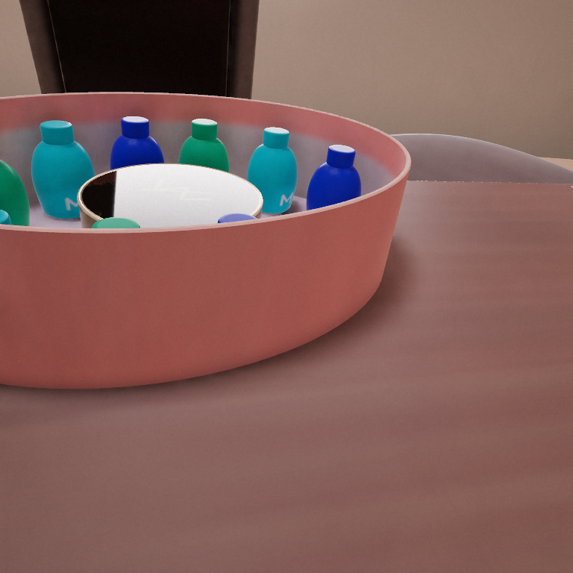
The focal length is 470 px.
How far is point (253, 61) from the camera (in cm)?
45.8
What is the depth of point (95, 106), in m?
0.23
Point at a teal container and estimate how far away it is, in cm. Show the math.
Position in the image: (69, 163)
Edge pixels: (63, 120), (63, 218)
Size in the image = 218 - 120 = 98 px
True size: about 4.4 cm
Distance from the camera = focal length * true size / size in the image = 470 * 4.4 / 98 = 21.1 cm
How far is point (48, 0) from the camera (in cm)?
39.6
